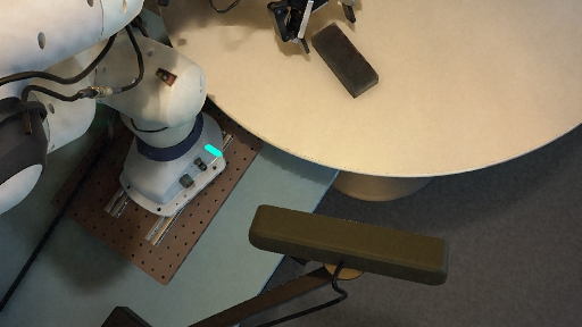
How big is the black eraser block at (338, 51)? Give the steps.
Physical size ≈ 12.7 cm
Endpoints: (321, 30), (368, 89)
Apparent size = sqrt((368 - 321)^2 + (89 - 30)^2) = 75 px
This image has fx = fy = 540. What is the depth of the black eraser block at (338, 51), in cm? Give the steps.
Depth = focal length * physical size / apparent size = 540 * 12.7 / 75 = 91.4 cm
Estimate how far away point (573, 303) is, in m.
1.764
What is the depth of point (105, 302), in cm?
104.4
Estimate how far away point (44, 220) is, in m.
1.102
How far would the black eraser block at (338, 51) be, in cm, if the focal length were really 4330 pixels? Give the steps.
Depth = focal length * physical size / apparent size = 4330 * 12.7 / 75 = 733.2 cm
